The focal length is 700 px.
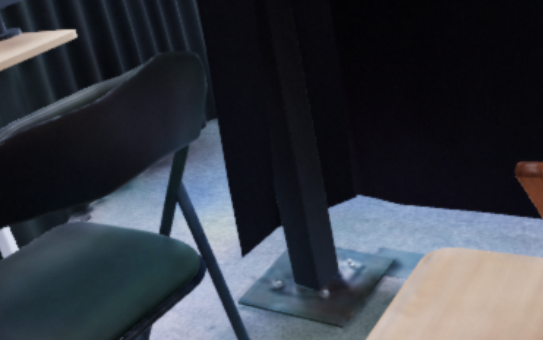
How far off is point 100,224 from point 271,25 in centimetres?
54.2

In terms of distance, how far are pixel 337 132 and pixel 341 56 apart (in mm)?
183

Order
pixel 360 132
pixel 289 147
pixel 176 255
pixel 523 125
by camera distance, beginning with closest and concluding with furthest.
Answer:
pixel 176 255 → pixel 523 125 → pixel 289 147 → pixel 360 132

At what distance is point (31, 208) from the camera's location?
81.6 cm

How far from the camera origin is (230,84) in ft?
4.88

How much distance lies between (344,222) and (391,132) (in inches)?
17.28

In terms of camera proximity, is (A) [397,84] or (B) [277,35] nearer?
(B) [277,35]

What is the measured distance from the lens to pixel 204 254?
1198 mm

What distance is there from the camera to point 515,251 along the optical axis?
1.74 meters

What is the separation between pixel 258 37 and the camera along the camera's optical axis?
1496 millimetres

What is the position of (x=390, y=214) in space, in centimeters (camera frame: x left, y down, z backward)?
(-33.6, 12.8, -202.6)

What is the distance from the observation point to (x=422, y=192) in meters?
1.69

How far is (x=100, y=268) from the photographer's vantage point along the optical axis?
1137mm

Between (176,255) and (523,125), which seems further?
(523,125)

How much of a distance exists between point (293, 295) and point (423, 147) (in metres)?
0.47

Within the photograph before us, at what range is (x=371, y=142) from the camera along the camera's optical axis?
5.656 ft

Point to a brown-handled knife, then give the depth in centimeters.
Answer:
[536,183], 39.7 centimeters

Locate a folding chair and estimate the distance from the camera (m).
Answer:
(94, 299), 1.061 m

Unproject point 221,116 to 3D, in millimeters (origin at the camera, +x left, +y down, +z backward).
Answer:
(107, -114, -1502)
